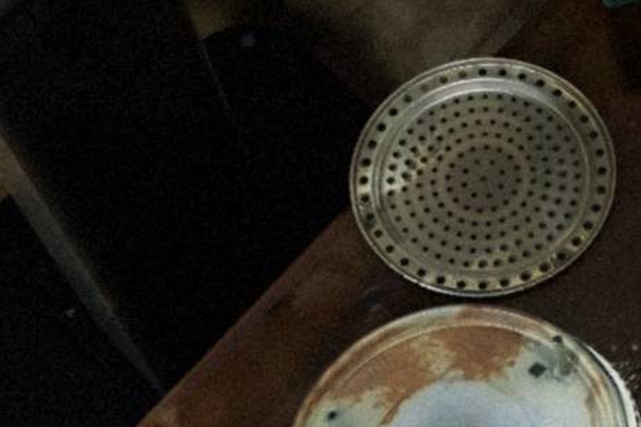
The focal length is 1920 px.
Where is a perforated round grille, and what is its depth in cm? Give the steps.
Pixel: (381, 171)
Edge pixels: (350, 176), (615, 176)
Apparent size = 615 - 350 = 265 px
Physical size ~ 17.2 cm
Depth = focal length * physical size / apparent size = 1920 * 17.2 / 265 = 124.6 cm
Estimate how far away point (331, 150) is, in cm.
168.5
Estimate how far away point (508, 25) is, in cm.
219.1
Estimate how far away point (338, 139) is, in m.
1.690
